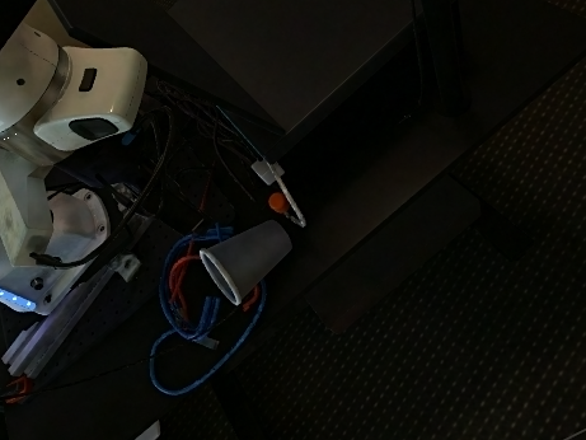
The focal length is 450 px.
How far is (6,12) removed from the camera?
10.3 centimetres

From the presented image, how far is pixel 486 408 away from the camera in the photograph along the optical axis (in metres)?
1.074

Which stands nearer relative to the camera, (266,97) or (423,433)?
(266,97)

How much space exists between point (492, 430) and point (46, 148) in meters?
1.103

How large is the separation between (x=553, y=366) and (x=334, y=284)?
53.0 centimetres

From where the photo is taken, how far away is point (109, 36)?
0.379 metres

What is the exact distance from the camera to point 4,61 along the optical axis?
11.29 inches

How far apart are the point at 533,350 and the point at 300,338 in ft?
1.925

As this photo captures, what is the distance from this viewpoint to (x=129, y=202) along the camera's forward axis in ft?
1.055

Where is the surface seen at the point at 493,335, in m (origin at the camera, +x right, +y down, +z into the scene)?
(0.495, 0.284, 1.129)

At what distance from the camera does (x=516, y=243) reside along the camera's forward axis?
3.572 ft

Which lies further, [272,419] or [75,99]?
[272,419]

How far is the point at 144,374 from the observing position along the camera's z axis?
642 millimetres

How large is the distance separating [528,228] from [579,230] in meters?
0.112

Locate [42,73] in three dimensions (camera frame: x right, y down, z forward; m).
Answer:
(-0.172, -0.101, 0.306)

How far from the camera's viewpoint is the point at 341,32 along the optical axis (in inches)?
22.48

